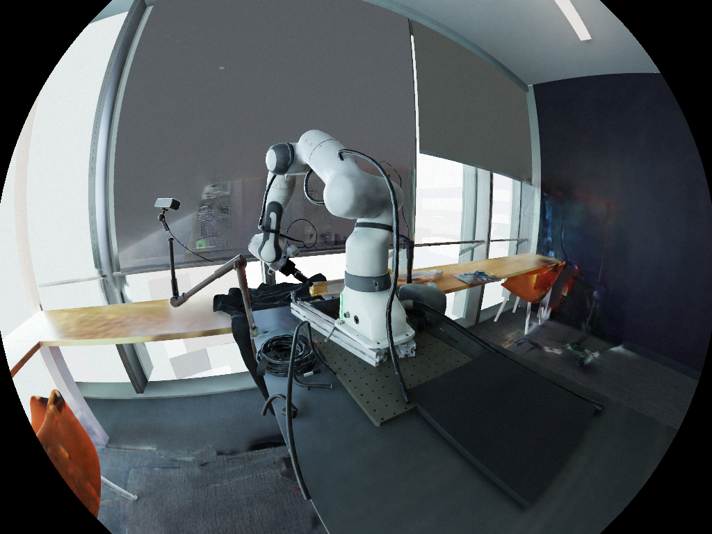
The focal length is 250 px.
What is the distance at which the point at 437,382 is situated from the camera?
1.523ft

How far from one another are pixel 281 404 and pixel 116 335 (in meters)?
0.900

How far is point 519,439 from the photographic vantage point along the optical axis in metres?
0.283

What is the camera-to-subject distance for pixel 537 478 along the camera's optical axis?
19.7cm

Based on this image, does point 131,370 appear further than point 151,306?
Yes

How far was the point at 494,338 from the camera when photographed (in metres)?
2.146

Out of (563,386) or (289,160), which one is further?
(289,160)

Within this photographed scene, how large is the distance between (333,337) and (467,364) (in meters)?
0.353

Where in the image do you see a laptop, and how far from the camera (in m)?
(487,278), 1.533 m

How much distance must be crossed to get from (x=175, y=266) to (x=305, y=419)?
125.9 cm

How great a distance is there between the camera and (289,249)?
112.7 cm

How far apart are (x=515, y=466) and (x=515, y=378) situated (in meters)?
0.242

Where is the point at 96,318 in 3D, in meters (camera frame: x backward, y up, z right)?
(-0.765, -0.264, -1.337)

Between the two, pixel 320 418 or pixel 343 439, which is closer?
pixel 343 439

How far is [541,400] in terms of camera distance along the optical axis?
35.4 cm

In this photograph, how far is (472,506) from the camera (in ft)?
0.650

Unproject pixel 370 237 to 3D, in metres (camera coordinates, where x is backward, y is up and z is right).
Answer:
(-0.593, 0.071, 0.034)

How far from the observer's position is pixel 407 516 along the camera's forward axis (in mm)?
203
